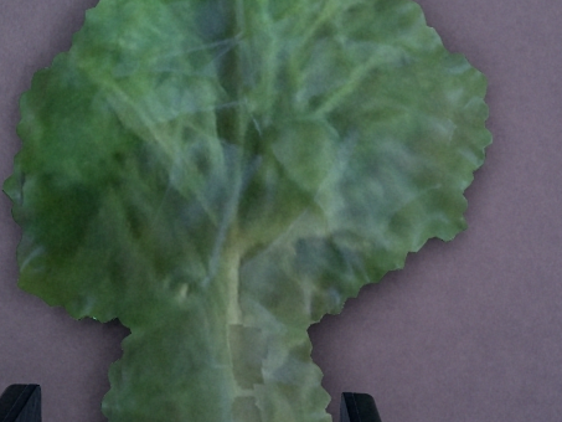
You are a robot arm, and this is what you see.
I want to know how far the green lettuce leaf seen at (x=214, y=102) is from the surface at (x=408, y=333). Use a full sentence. From the green lettuce leaf seen at (x=214, y=102) to the surface at (x=408, y=333) it is 8 centimetres.
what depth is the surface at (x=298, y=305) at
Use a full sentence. The camera is separated from the surface at (x=298, y=305) by 20 centimetres.
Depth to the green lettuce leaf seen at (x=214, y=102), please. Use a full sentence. From the viewpoint of this photo, the green lettuce leaf seen at (x=214, y=102) is 19 centimetres away.
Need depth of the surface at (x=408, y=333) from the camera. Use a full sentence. From the lens, the surface at (x=408, y=333) is about 21 centimetres away.
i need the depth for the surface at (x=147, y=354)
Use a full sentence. From where the picture was taken, the surface at (x=147, y=354) is about 20 centimetres away.
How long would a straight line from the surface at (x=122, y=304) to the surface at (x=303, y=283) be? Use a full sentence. In the real scene, the surface at (x=122, y=304) and the surface at (x=303, y=283) are separated by 5 centimetres, point to point.
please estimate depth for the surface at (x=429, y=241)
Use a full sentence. Along the camera's viewing axis, the surface at (x=429, y=241) is 21 centimetres out.
